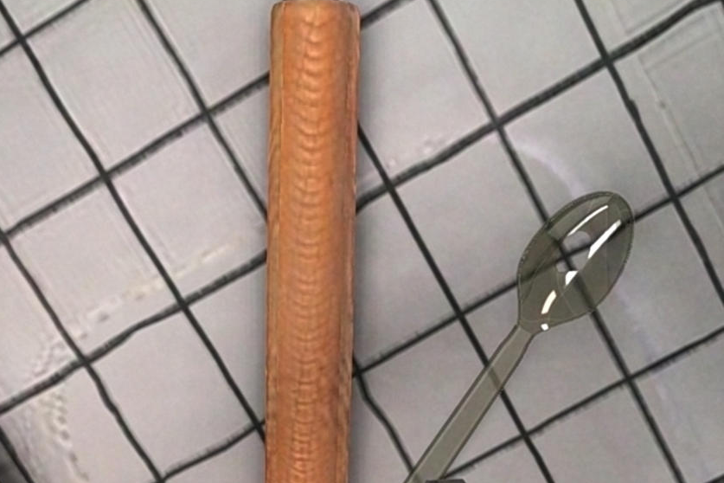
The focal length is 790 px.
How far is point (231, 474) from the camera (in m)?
0.267
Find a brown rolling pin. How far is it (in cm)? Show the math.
Pixel: (321, 198)
Edges: (265, 362), (352, 364)
Size in pixels = √((352 − 265)² + (364 − 362)²) = 87 px
Real size ≈ 2.7 cm
Distance from the camera = focal length × real size ÷ size in pixels = 790 × 2.7 ÷ 87 = 24.5 cm
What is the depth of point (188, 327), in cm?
25.8
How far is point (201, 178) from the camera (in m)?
0.248
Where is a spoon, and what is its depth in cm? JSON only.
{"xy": [607, 255], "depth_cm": 25.0}
